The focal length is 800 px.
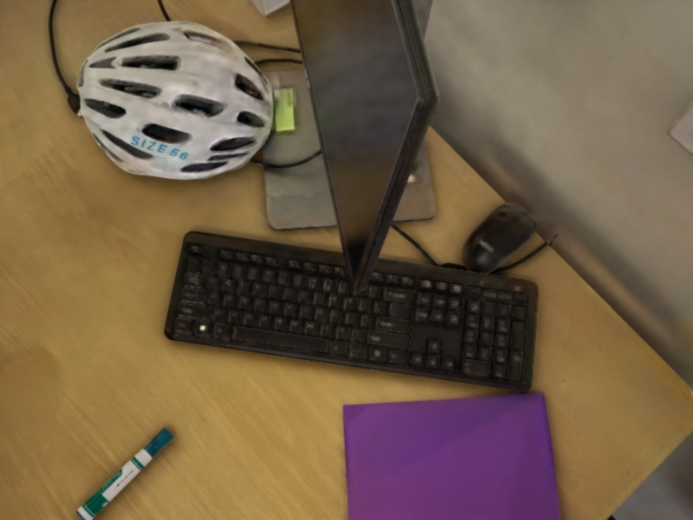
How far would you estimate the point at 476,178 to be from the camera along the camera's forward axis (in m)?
1.09

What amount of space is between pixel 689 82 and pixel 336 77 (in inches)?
13.84

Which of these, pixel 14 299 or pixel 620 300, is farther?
pixel 620 300

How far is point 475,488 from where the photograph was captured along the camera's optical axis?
924 millimetres

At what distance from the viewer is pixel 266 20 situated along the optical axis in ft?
3.85

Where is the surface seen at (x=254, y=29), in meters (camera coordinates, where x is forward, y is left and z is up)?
(1.165, 0.134, 0.334)

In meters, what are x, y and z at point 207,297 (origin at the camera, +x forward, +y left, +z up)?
(0.986, 0.171, -0.046)

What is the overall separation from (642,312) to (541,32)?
16.92 inches

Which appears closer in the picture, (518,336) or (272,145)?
(518,336)

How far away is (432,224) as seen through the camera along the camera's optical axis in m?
1.06

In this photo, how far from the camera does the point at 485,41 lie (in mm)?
1026

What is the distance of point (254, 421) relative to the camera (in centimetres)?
95.0

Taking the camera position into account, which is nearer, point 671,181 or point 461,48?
point 671,181

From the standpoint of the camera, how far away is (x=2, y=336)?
0.97 metres

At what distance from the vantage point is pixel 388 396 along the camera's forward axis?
3.179 ft

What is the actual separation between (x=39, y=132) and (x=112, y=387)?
37.3 cm

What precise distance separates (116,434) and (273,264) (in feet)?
0.89
